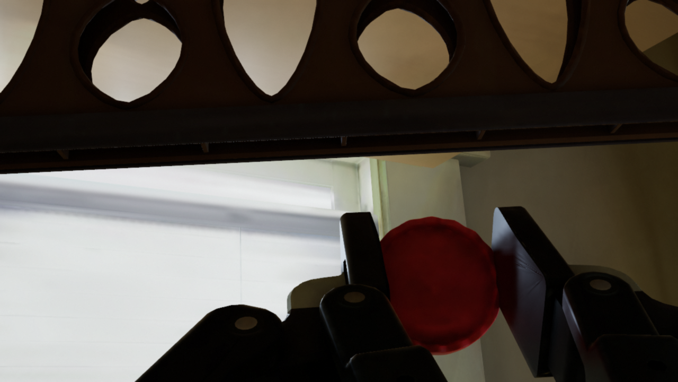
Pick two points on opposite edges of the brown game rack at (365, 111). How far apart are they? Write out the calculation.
True size ~ 16.1 cm
Edges: (4, 88), (647, 57)
Apparent size = sqrt((647 - 4)**2 + (88 - 57)**2) = 644 px
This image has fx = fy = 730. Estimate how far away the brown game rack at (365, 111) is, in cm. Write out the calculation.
Distance from the camera = focal length * true size / apparent size = 730 * 16.1 / 644 = 18.3 cm
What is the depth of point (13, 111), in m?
0.176
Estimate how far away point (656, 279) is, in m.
1.130
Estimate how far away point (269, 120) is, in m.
0.176
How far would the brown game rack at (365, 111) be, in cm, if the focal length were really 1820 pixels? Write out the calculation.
Distance from the camera = focal length * true size / apparent size = 1820 * 16.1 / 644 = 45.5 cm
